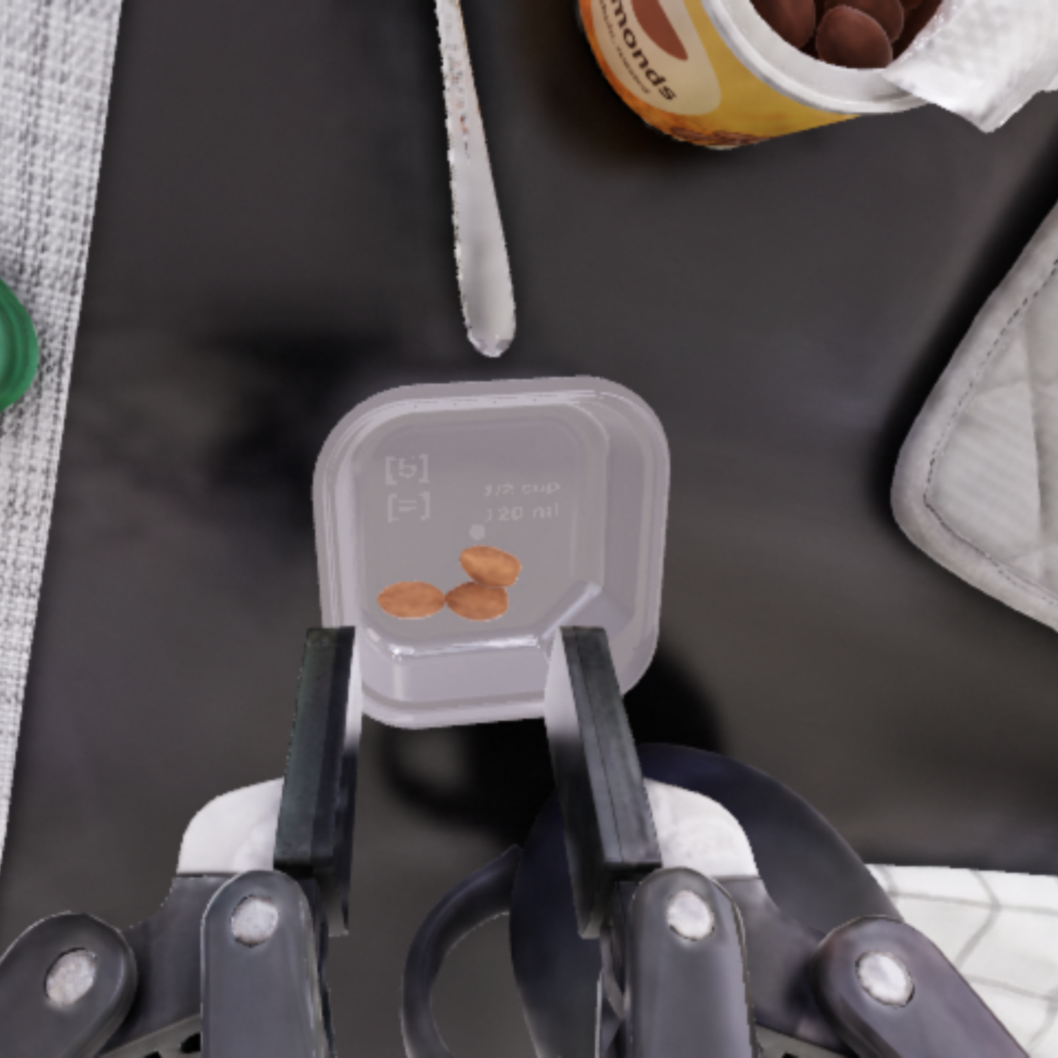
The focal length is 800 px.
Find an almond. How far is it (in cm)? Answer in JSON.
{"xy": [490, 602], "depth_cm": 23.5}
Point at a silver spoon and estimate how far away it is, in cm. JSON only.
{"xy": [488, 311], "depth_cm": 21.3}
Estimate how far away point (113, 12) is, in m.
0.183
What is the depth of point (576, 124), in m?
0.204
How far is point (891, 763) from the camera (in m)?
0.285
